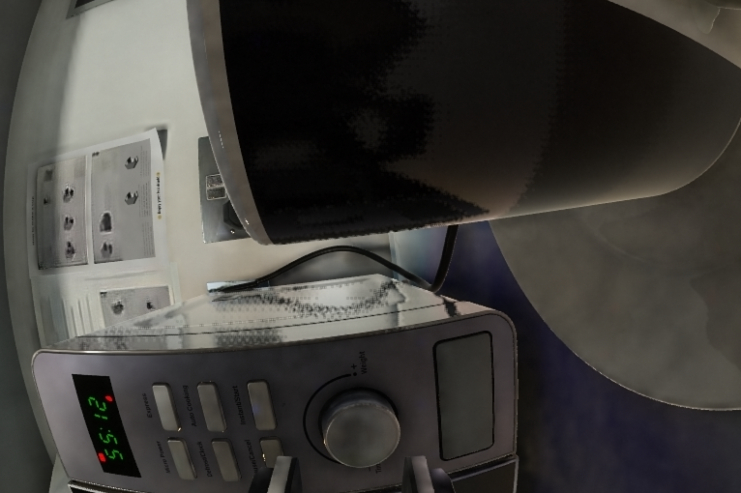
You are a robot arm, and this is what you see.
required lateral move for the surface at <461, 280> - Right
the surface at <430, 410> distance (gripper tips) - 0.048 metres
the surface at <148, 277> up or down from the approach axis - Down
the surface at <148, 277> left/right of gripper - Left
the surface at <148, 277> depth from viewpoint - 0.420 metres
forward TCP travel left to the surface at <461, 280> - 0.145 metres
